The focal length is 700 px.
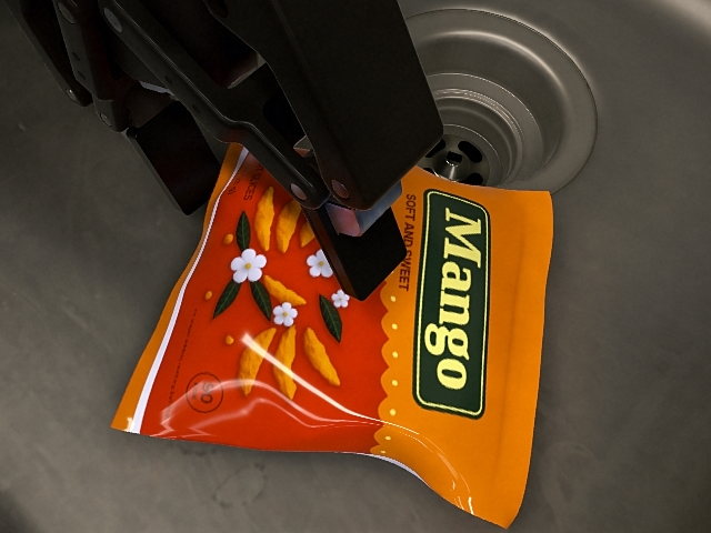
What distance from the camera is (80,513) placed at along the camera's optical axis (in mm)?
222

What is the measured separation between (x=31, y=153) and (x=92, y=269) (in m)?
0.059

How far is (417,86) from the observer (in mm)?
145

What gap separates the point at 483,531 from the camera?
230mm

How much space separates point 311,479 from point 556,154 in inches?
7.03

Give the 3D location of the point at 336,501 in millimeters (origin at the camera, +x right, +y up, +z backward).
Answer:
(-6, -78, -232)

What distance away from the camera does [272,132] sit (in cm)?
16.0

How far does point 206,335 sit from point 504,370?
0.320 feet

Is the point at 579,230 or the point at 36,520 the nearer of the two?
the point at 36,520

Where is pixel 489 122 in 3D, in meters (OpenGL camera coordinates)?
(0.070, 0.075, -0.365)

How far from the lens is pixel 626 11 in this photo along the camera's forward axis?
1.116ft

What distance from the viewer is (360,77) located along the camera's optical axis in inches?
5.31

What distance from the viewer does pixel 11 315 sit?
0.250m

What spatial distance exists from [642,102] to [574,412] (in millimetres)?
156

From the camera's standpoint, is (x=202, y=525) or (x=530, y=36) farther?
(x=530, y=36)

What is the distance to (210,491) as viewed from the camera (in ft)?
0.752

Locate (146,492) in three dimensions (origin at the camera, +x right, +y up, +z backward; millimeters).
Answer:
(-68, -74, -227)

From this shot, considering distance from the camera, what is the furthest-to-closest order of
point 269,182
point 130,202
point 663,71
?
point 663,71, point 130,202, point 269,182

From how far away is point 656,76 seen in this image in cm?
32.7

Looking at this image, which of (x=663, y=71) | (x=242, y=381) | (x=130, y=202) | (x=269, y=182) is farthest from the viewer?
(x=663, y=71)

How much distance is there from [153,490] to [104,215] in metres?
0.108

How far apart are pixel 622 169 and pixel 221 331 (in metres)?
0.192
